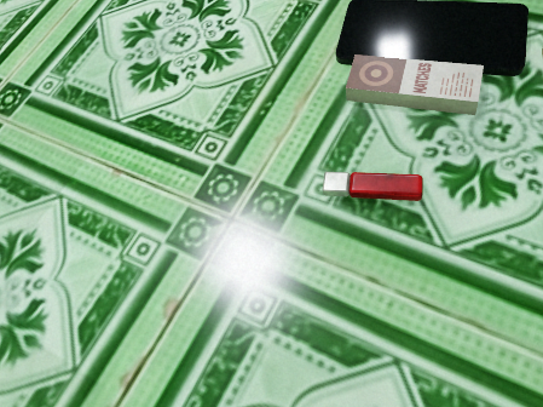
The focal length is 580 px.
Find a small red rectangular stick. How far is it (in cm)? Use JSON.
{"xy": [336, 183], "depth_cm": 62.1}
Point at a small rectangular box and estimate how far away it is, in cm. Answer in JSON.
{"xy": [410, 80], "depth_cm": 65.8}
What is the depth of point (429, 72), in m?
0.659
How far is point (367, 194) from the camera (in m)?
0.607
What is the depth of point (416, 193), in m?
0.593
